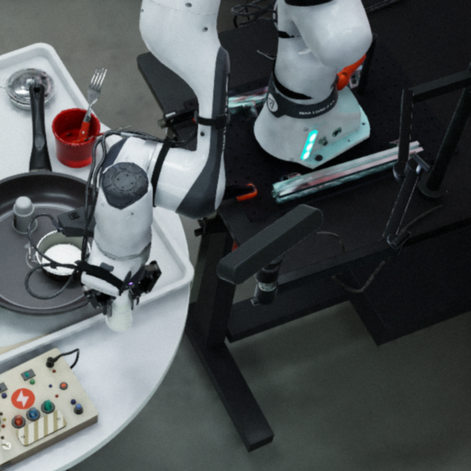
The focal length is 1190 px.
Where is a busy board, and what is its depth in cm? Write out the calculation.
Location: (36, 405)
Edge pixels: (8, 370), (47, 447)
Apparent span = sqrt((47 - 8)^2 + (447 - 370)^2) = 86 px
Real span ≈ 15.3 cm
Distance from the camera = focal length * real span / apparent span = 1190 * 15.3 / 86 = 211.7 cm
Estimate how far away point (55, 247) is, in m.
2.187
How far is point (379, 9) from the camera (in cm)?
251.1
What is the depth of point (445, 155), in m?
2.156
